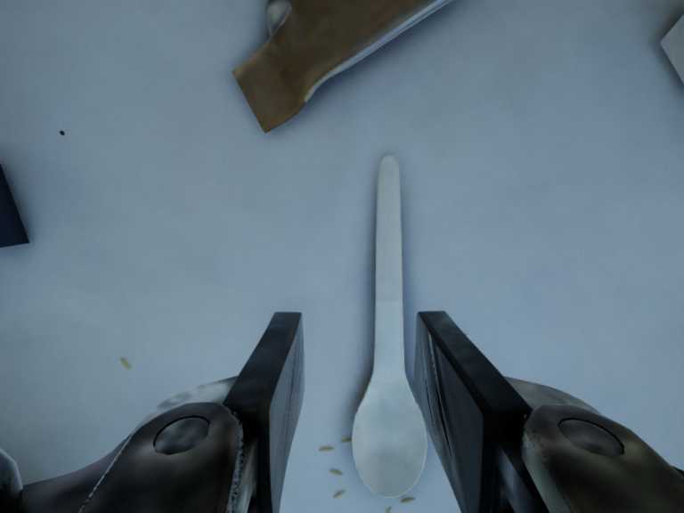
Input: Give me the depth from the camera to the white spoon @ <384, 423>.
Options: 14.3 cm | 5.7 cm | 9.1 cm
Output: 14.3 cm
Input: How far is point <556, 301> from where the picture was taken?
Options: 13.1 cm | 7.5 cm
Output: 13.1 cm
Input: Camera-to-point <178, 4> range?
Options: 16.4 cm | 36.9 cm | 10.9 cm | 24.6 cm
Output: 10.9 cm
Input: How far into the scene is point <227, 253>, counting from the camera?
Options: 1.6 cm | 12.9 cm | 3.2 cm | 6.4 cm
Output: 12.9 cm
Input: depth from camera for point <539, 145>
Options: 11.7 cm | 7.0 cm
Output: 11.7 cm
